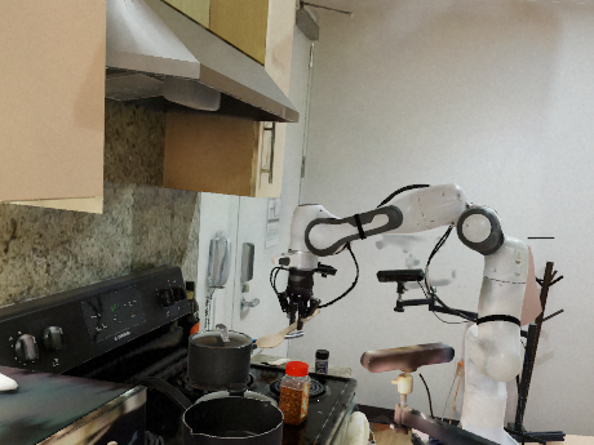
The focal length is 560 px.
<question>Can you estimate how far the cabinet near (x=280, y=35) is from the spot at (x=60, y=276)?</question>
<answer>about 0.97 m</answer>
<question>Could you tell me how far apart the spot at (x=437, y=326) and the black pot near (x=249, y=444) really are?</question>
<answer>about 2.44 m</answer>
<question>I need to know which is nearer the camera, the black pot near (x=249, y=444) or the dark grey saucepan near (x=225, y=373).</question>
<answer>the black pot</answer>
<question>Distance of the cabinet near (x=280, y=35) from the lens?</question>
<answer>about 1.82 m</answer>
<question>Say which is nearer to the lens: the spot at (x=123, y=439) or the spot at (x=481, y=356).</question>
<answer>the spot at (x=123, y=439)</answer>
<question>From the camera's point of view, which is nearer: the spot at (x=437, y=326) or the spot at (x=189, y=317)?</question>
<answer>the spot at (x=189, y=317)</answer>
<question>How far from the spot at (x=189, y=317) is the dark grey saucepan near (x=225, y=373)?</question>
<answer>about 0.37 m</answer>
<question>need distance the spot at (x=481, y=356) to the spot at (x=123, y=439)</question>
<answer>about 0.83 m</answer>
